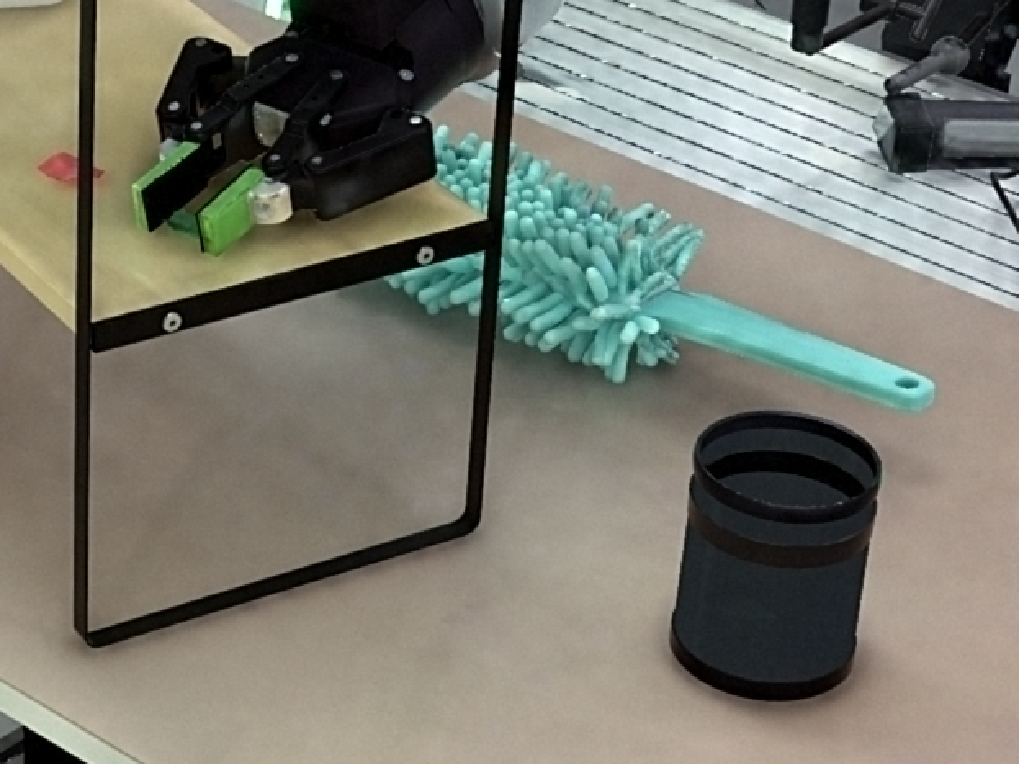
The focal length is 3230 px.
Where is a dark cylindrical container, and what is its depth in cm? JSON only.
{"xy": [758, 640], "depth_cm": 136.3}
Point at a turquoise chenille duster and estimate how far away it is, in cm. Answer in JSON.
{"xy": [566, 288], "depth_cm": 160.3}
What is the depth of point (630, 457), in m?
1.547
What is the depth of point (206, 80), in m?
1.439
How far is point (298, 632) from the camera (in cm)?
141.5
